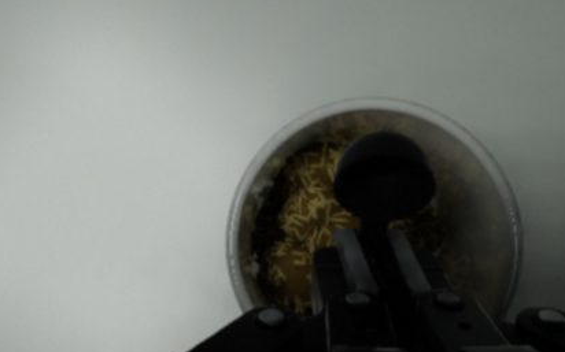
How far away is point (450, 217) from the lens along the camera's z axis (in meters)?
0.231

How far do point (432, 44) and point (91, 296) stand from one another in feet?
0.644

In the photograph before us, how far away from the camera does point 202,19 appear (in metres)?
0.283

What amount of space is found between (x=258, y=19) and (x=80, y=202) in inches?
4.69

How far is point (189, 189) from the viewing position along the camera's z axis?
10.91 inches

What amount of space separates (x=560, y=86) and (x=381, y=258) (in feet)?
0.570

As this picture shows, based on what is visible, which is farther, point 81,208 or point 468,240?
point 81,208

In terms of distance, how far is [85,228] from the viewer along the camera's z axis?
0.275m

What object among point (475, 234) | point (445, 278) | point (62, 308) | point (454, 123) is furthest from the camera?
point (62, 308)

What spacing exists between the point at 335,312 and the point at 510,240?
82 millimetres

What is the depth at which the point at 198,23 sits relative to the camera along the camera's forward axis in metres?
0.283

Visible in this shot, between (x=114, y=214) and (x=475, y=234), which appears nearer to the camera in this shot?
(x=475, y=234)

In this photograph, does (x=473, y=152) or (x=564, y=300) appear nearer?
(x=473, y=152)

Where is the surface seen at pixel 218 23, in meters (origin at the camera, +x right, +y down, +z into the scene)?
(-0.030, -0.071, 0.283)

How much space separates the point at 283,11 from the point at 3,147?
0.146 metres

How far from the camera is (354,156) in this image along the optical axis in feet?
0.451

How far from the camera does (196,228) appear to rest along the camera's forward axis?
276mm

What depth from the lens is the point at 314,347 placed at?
0.117 meters

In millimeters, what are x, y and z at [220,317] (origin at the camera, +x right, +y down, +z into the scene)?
(-29, 65, 273)

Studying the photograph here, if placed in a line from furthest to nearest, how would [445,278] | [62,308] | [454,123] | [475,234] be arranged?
[62,308] → [475,234] → [454,123] → [445,278]

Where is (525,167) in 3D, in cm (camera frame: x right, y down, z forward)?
(11.1, -0.4, 28.0)

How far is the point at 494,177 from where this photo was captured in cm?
18.0
